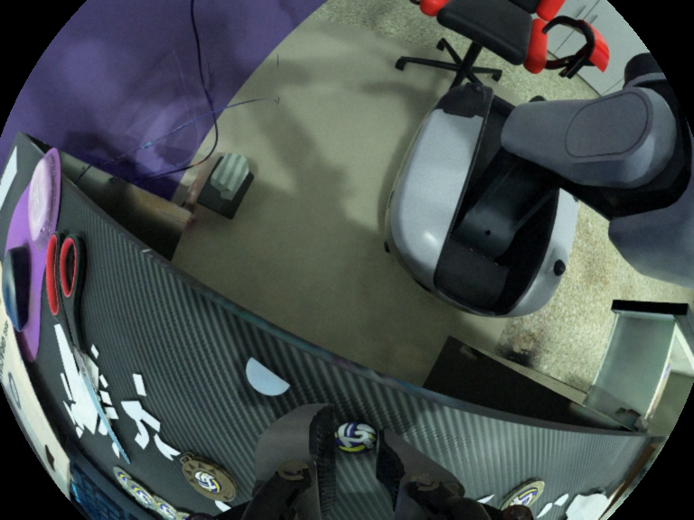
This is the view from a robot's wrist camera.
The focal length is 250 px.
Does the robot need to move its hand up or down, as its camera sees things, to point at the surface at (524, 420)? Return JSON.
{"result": "down"}
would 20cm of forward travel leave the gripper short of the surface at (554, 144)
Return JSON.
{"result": false}
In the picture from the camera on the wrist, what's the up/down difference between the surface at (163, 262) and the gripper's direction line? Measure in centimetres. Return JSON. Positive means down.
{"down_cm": -8.6}
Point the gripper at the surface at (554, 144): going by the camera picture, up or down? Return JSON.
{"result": "up"}
